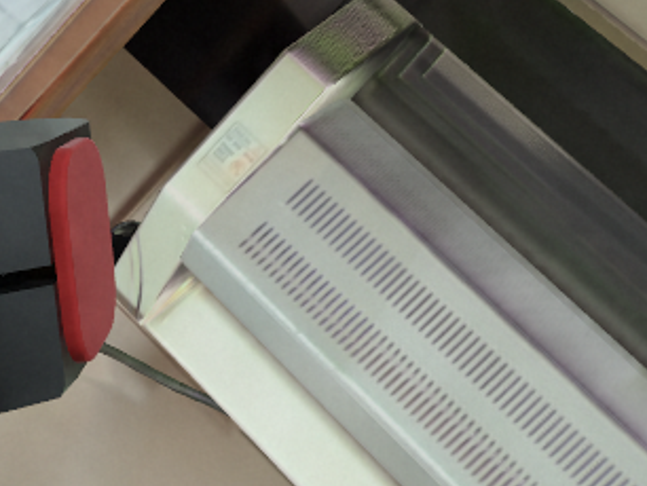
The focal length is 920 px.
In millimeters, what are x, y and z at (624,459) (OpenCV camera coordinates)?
(158, 114, 479)

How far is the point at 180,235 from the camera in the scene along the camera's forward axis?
549 mm

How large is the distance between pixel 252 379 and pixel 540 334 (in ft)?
0.588

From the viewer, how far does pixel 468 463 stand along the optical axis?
49.2 cm

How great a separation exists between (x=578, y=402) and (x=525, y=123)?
16.9 centimetres

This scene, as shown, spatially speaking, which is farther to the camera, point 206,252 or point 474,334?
point 206,252

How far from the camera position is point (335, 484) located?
55.2 centimetres

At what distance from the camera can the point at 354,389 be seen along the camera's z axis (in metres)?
0.507

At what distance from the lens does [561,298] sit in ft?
1.712

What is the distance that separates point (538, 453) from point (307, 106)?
23.1 centimetres

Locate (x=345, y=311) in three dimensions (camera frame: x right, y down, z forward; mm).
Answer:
(13, 38, 514)

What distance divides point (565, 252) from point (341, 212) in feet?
0.446

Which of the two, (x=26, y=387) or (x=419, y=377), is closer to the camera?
(x=26, y=387)

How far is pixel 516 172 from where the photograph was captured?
1.790ft

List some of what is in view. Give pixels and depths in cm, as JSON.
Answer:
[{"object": "cable", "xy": [132, 360], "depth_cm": 59.2}]

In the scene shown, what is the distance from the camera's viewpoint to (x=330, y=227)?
522 mm

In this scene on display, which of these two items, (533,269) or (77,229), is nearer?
(77,229)

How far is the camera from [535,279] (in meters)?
0.522
